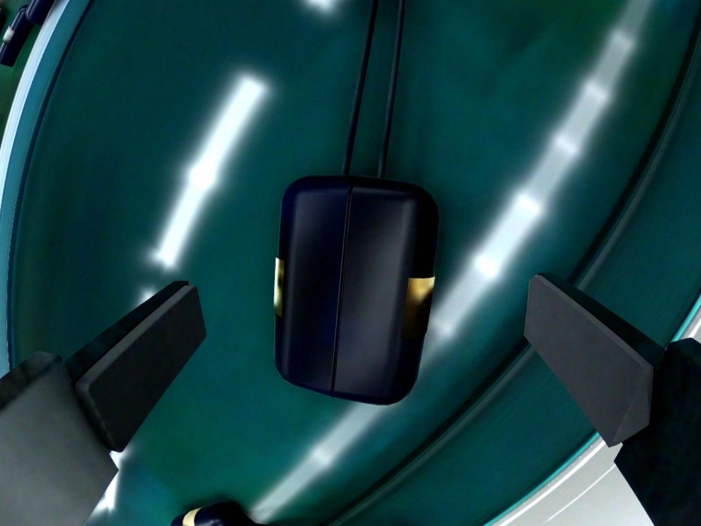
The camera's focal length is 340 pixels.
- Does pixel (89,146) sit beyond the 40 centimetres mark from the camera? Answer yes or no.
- no
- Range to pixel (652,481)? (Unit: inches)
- 1.2 inches or so.
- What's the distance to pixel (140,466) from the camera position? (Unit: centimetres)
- About 22.5 centimetres from the camera.
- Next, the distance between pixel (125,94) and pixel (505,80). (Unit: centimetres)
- My estimate is 22.5 centimetres.
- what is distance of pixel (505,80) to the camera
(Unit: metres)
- Pixel (505,80) sits about 0.119 metres away.
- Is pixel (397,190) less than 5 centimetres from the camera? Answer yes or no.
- no
